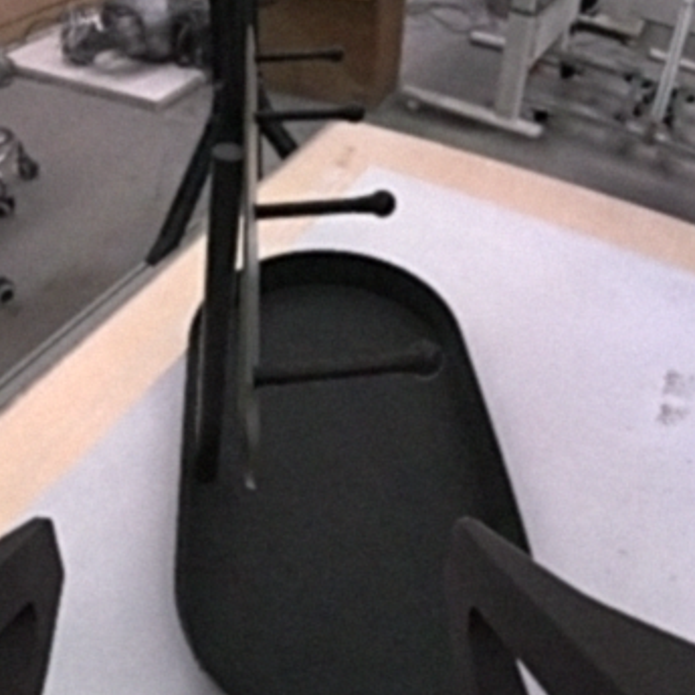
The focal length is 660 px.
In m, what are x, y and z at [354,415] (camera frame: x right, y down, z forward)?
(0.004, 0.038, 0.368)

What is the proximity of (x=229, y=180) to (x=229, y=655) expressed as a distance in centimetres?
20.0

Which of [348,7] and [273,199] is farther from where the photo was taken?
[348,7]

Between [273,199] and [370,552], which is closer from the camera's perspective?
[370,552]

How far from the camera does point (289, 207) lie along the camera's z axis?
0.188 m

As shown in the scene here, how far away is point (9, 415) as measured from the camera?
14.73 inches

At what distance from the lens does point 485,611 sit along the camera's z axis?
8.9 cm

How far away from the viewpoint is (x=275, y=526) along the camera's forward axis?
0.316 meters

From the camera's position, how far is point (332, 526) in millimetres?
319

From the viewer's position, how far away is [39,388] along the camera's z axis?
0.392m

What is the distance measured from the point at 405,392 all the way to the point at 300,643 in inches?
6.21

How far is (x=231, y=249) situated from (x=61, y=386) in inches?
8.86

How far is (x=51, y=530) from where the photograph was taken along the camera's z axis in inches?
3.85

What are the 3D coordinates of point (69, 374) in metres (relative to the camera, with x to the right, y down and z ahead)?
(-0.178, 0.021, 0.403)

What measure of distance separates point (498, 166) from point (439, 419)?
0.346 m

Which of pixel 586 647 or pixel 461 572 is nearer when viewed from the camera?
pixel 586 647

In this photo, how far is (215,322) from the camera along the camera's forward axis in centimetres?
25.2

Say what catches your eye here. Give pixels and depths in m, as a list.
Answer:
- black peg stand (356, 352): 0.401 m
